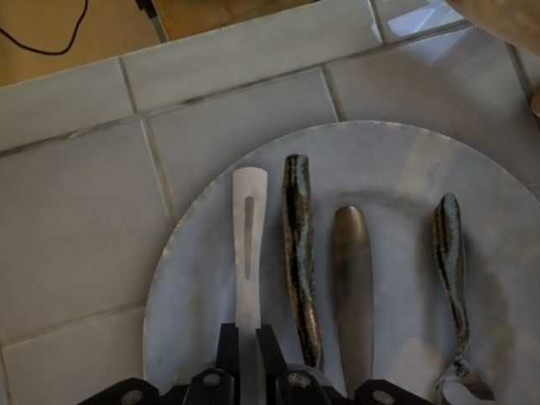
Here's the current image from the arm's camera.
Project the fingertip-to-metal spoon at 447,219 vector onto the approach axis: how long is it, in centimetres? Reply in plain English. The metal spoon at 447,219 is 1.8 centimetres ahead.
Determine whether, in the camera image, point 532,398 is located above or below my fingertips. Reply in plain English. In the camera image, point 532,398 is below the fingertips.
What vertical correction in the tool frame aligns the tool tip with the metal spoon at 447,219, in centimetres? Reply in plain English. Just 5.4 centimetres up.
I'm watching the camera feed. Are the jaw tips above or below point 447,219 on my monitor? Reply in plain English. The jaw tips appear below point 447,219 in the photo.
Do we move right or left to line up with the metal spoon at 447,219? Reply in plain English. I'm going with right.
